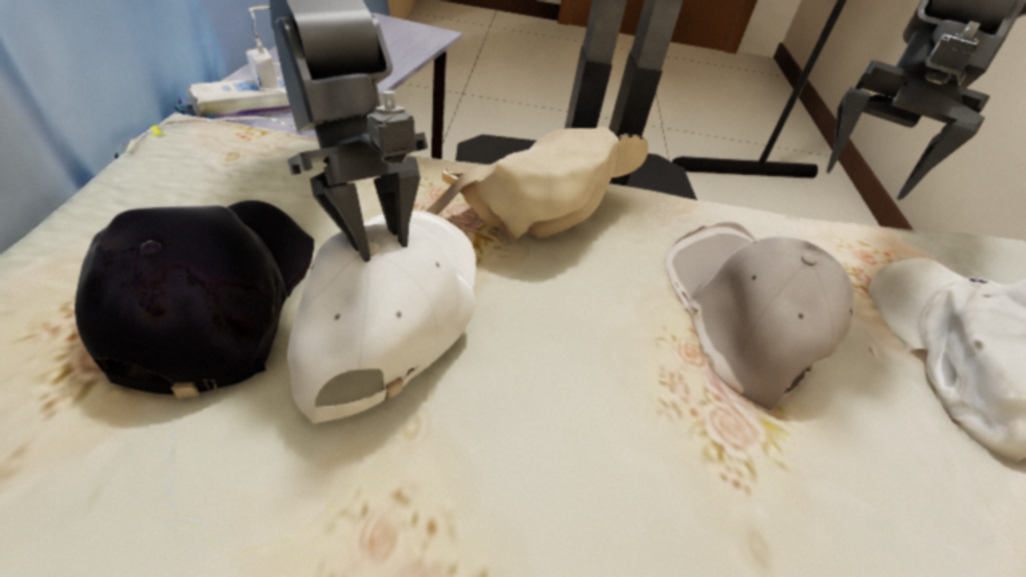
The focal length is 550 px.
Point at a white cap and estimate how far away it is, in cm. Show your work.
Pixel: (404, 299)
Endpoints: (319, 249), (424, 369)
Apparent span = sqrt((424 - 319)^2 + (369 - 249)^2) = 159 px
Actual span: about 14.4 cm
Distance from the camera = focal length * actual span / apparent span = 550 * 14.4 / 159 = 49.8 cm
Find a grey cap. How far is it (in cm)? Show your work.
Pixel: (807, 303)
Endpoints: (698, 348), (813, 244)
Apparent span = sqrt((813 - 698)^2 + (348 - 244)^2) = 155 px
Actual span: about 16.3 cm
Distance from the camera = focal length * actual span / apparent span = 550 * 16.3 / 155 = 57.8 cm
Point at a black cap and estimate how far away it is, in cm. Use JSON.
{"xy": [179, 307], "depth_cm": 45.7}
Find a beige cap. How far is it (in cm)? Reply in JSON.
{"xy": [560, 171], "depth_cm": 62.5}
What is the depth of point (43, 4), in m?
0.60
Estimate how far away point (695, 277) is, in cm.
70.7
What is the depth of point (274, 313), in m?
0.54
